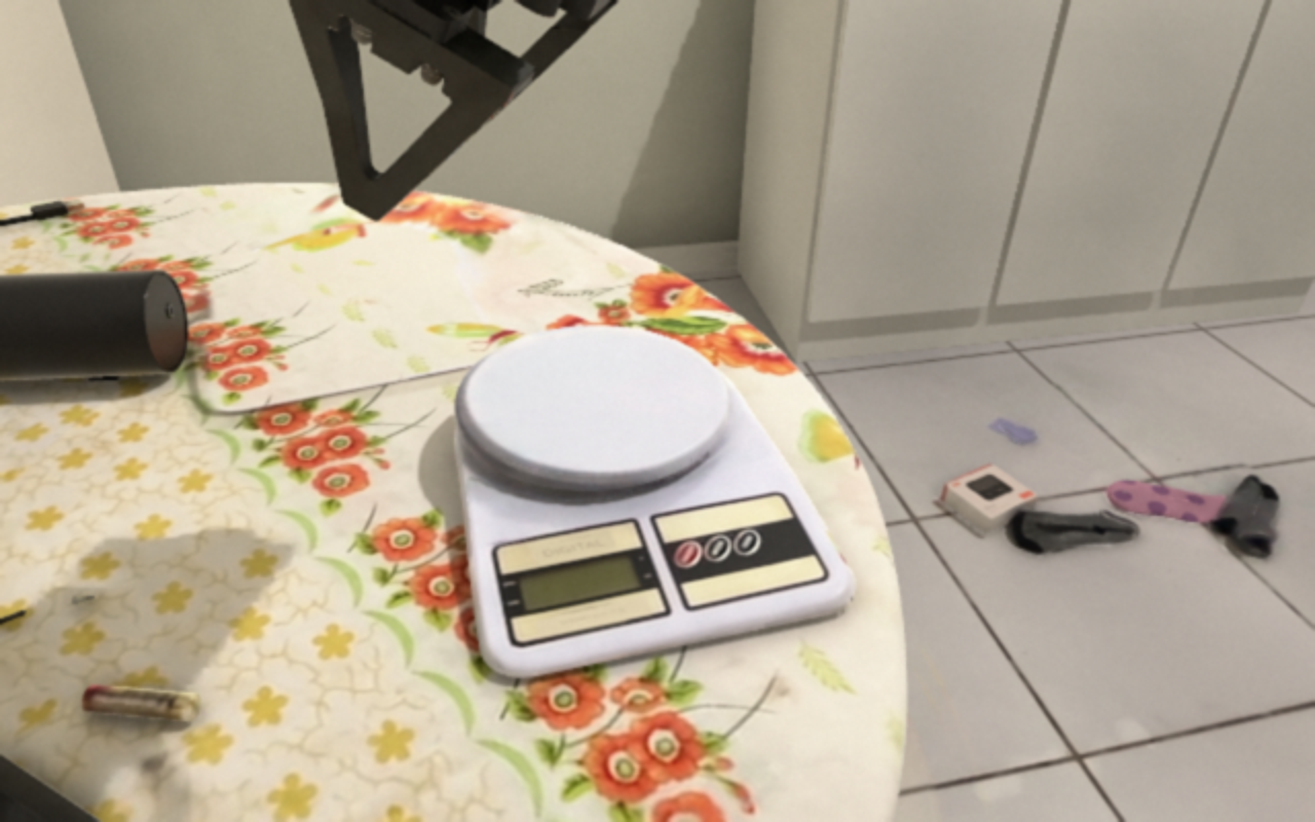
**Question:** Quick one: is the white kitchen scale under 6 centimetres wide? Return a boolean.
**Answer:** False

**Question:** Give an estimate of the distance between the gold red battery seen at (x=120, y=699) and the small white box seen at (x=979, y=506).
**Answer:** 133.2 centimetres

**Question:** What's the distance to the white kitchen scale from the camera position?
**Answer:** 42.2 centimetres

